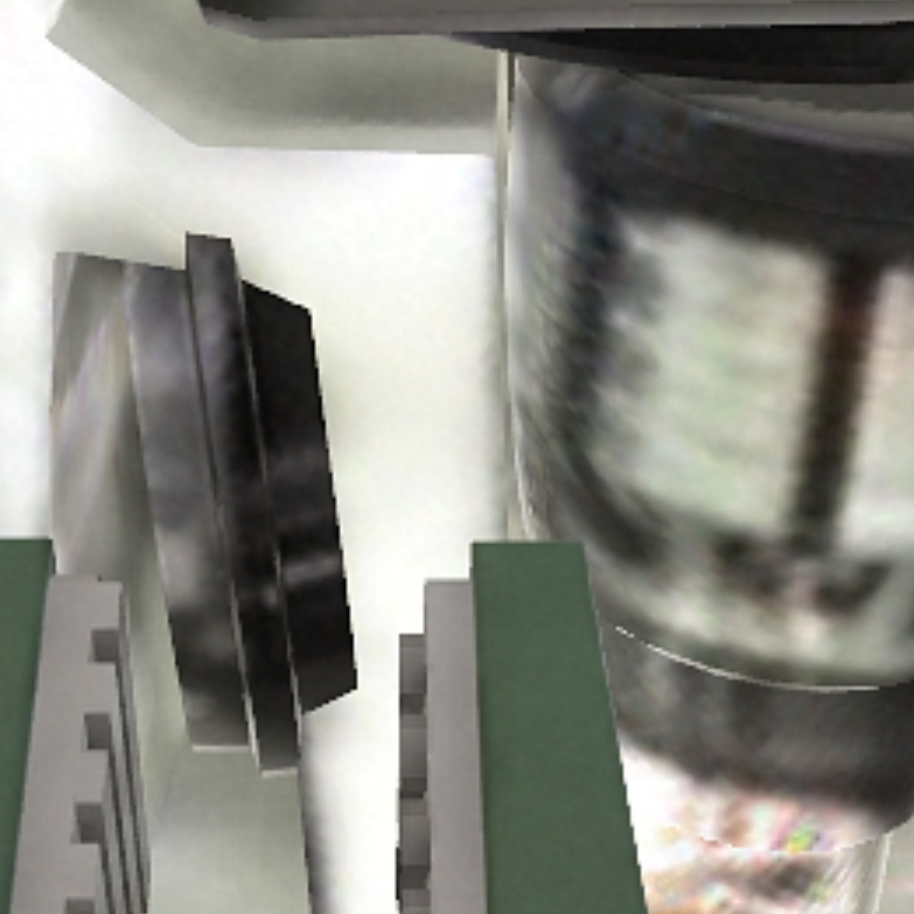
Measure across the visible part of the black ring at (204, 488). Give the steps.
Physical size ~ 1.0 cm
Edge pixels: (150, 516), (335, 491)
Apparent size = sqrt((335 - 150)**2 + (516 - 491)**2) = 187 px
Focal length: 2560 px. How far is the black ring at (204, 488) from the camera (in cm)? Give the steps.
Distance = focal length * physical size / apparent size = 2560 * 1.0 / 187 = 13.7 cm
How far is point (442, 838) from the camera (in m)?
0.10
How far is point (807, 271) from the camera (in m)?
0.13
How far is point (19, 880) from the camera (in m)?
0.10
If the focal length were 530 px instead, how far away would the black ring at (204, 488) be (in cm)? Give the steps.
Distance = focal length * physical size / apparent size = 530 * 1.0 / 187 = 2.8 cm
